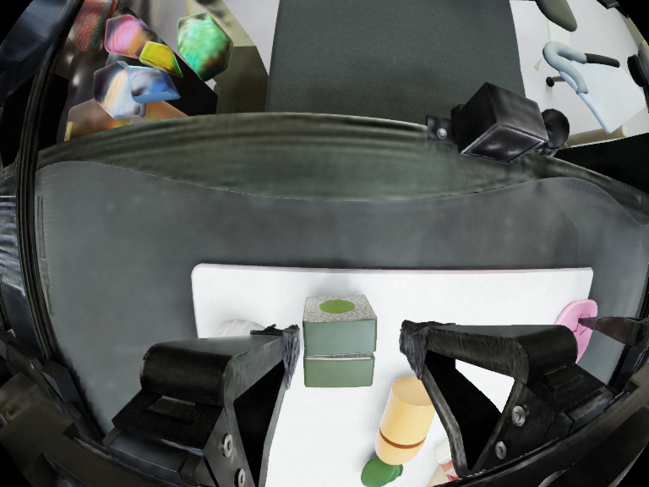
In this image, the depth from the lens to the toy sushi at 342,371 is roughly 12.9 cm.
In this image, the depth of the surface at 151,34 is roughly 18.1 cm.
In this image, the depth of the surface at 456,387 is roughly 7.5 cm.
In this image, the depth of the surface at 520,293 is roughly 16.5 cm.
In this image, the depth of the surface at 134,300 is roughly 16.7 cm.
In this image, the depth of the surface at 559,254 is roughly 16.7 cm.
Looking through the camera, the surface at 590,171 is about 15.6 cm away.
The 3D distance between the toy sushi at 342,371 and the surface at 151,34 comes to 37.0 cm.
